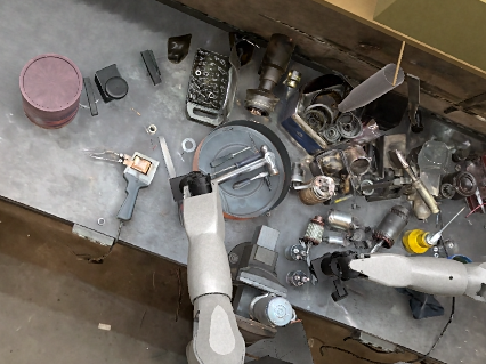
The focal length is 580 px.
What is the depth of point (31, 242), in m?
2.58
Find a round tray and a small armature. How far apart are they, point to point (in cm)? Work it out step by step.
Round tray: pixel (234, 204), depth ≈ 183.7 cm
Small armature: pixel (312, 239), depth ≈ 182.1 cm
Difference in the image plane ≈ 26.7 cm
Depth difference = 183.7 − 182.1 = 1.6 cm
Total distance = √(difference in the image plane² + depth difference²) = √(26.7² + 1.6²) = 26.7 cm
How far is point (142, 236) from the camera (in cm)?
174.5
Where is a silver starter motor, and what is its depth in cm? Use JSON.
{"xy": [274, 316], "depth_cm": 149.1}
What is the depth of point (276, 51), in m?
1.87
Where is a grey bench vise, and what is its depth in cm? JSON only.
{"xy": [245, 256], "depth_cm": 174.7}
